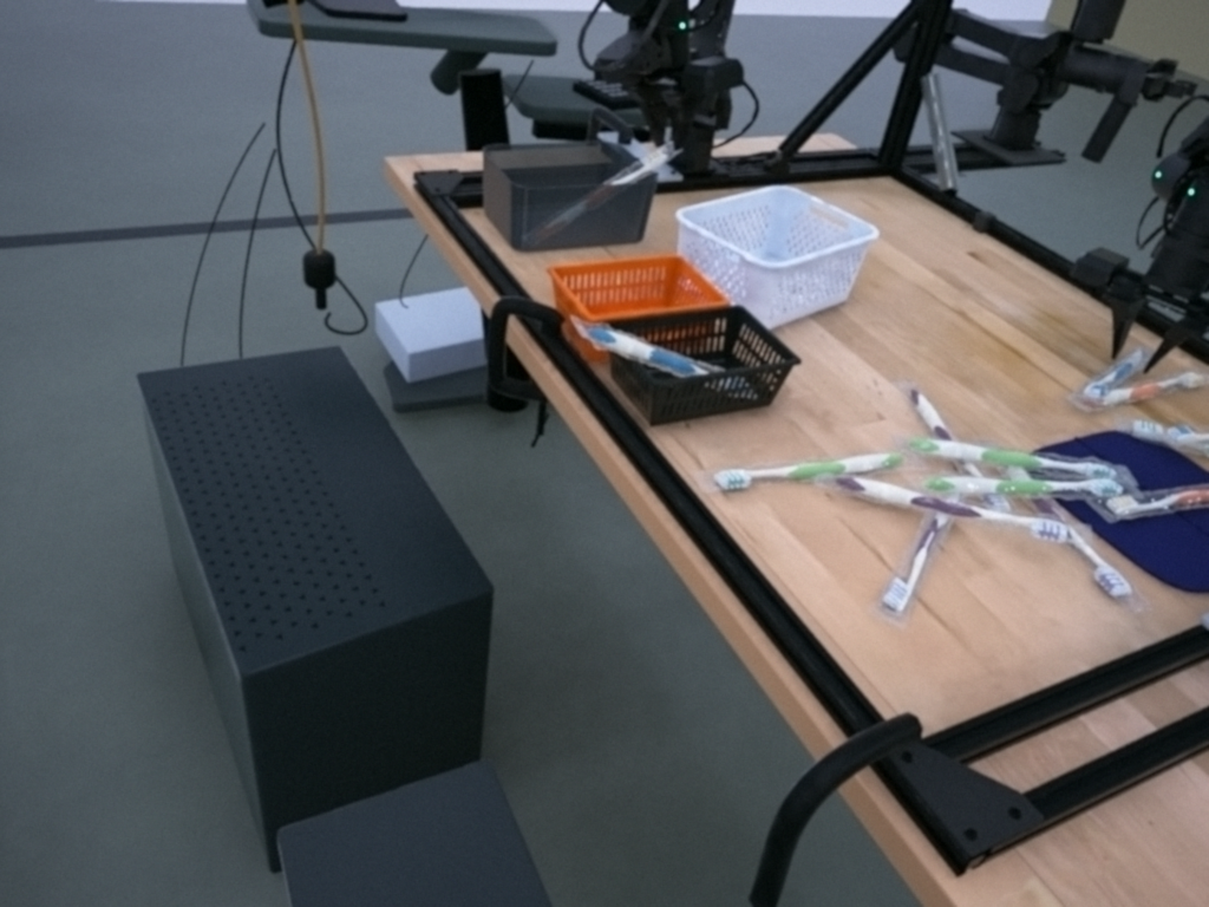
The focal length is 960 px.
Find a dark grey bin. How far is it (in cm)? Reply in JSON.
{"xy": [544, 215], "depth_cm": 108.7}
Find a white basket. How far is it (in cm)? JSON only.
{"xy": [768, 263], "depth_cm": 96.2}
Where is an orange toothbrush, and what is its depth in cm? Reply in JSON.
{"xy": [1139, 501], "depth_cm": 82.9}
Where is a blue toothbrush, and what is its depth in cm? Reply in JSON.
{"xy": [1115, 374], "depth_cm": 100.2}
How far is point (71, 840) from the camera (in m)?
1.261
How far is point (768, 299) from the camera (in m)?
0.995
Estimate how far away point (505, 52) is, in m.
1.636
